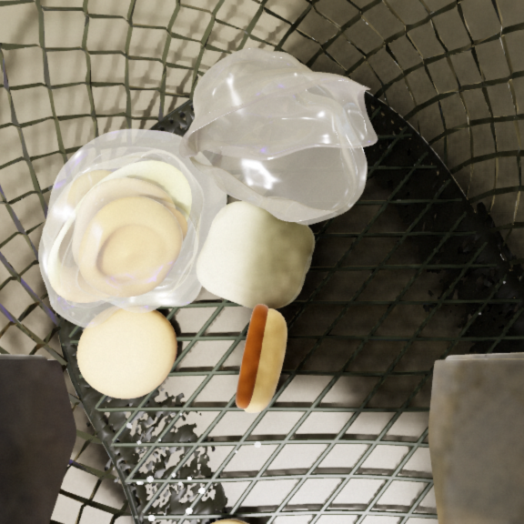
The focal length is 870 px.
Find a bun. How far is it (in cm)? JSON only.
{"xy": [110, 360], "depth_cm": 21.2}
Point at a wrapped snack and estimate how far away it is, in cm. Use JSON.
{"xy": [157, 210], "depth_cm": 19.7}
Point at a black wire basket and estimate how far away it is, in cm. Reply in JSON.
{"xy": [437, 200], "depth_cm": 21.8}
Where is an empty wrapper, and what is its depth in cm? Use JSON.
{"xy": [310, 139], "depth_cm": 20.7}
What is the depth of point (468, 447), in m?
0.07
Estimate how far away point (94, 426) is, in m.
0.22
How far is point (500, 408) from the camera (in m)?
0.06
